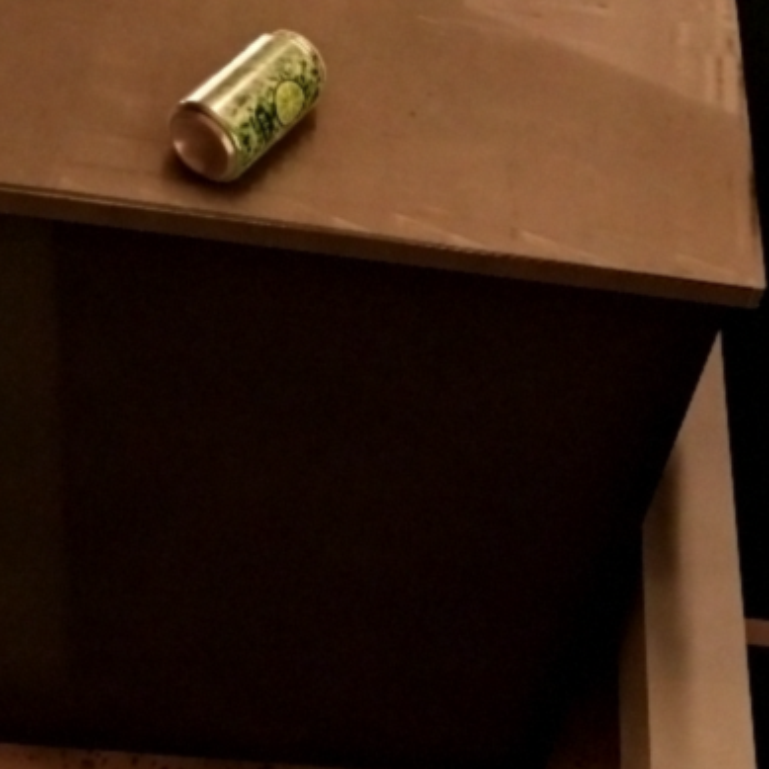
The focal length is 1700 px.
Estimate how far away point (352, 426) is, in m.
1.384
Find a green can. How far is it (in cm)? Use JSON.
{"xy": [287, 82], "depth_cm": 121.9}
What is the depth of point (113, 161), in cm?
121.3
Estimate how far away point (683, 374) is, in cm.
134.5
